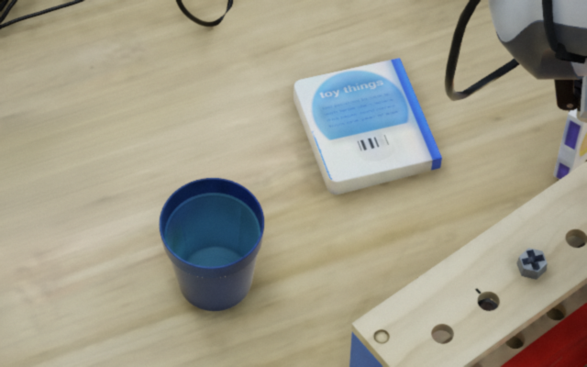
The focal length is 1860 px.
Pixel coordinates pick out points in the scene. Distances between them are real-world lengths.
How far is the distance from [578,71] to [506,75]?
1.851 ft

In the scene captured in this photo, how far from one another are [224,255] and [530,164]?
0.25 metres

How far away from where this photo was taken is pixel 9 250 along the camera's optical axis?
139.7 cm

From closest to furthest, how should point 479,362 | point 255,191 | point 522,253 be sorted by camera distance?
point 522,253 → point 479,362 → point 255,191

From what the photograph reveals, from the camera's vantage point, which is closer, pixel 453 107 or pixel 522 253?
pixel 522 253

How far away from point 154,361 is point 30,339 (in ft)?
0.30

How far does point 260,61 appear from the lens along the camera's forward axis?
1.49 metres

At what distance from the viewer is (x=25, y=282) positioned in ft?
4.54

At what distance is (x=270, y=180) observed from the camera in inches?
56.41

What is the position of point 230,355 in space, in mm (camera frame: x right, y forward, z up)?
(-46, 1352, -125)

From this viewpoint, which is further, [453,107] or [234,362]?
[453,107]

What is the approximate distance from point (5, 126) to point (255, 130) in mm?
197

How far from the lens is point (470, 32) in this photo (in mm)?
1511

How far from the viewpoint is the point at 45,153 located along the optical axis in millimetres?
1444

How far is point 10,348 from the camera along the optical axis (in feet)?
4.44

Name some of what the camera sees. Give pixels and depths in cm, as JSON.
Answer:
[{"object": "grey bolt", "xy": [531, 262], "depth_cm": 125.6}, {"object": "short dark blue cup", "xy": [217, 221], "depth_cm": 137.2}]

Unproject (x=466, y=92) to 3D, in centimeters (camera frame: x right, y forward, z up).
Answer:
(9.9, 106.3, 5.2)

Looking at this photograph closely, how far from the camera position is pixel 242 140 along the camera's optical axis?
4.765 feet
